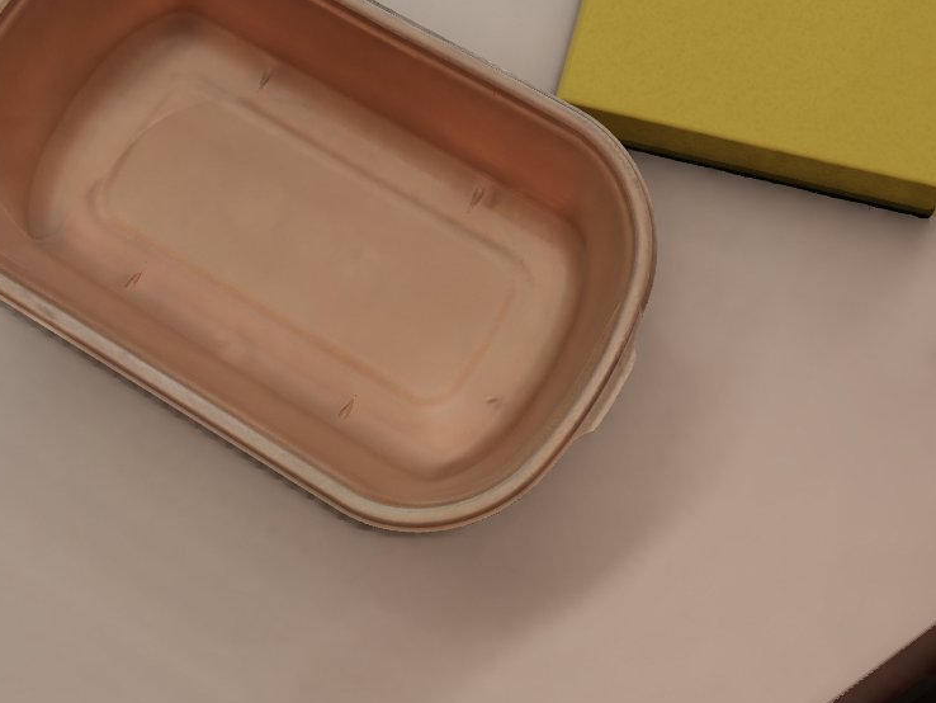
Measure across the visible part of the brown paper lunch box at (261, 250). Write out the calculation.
Physical span: about 11.3 cm
Opposite edges: (167, 403), (408, 17)
Span in the image = sqrt((408 - 167)^2 + (403 - 17)^2) = 455 px
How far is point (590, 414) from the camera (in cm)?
40.8
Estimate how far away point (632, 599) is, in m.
0.442
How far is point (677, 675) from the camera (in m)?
0.436
